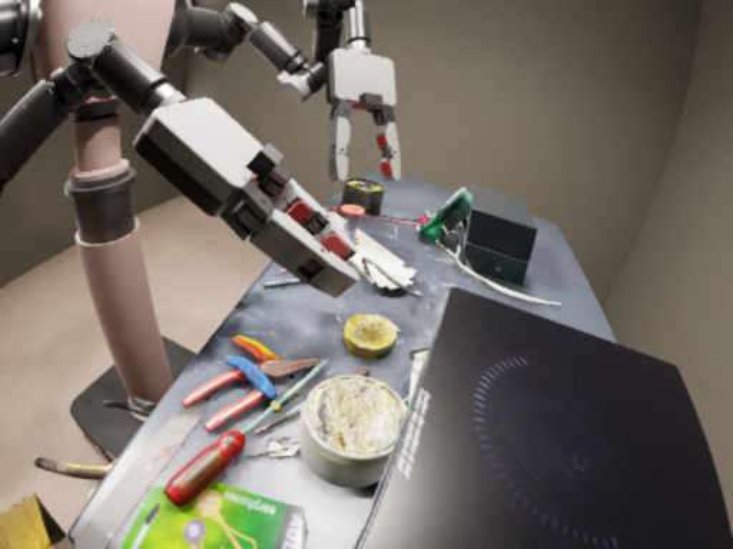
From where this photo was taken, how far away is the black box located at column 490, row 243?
~0.665 meters

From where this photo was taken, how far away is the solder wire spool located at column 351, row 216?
~0.639 meters

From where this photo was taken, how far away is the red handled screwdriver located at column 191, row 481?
~0.234 meters

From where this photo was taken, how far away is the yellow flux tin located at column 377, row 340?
~0.445 meters

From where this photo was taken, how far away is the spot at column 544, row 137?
~1.794 meters

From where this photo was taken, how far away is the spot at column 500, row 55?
~1.655 meters

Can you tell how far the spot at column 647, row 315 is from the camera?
~1.501 meters

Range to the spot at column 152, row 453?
~0.262 meters

